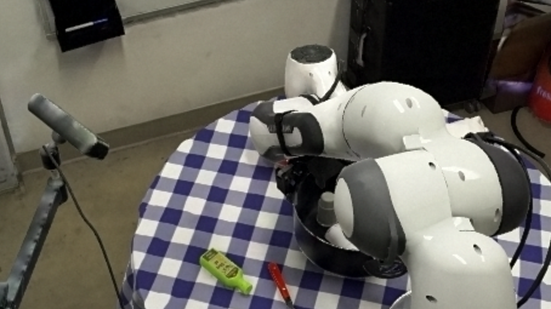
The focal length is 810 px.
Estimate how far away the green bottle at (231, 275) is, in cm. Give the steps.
Physical size ≈ 12.3 cm
Edges: (204, 253), (251, 291)
Size in the image = √((251 - 204)² + (291 - 253)²) = 60 px
Depth = focal length × physical size / size in the image = 810 × 12.3 / 60 = 166.1 cm
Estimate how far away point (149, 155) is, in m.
2.993
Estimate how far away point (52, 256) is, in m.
2.678
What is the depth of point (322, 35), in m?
2.963
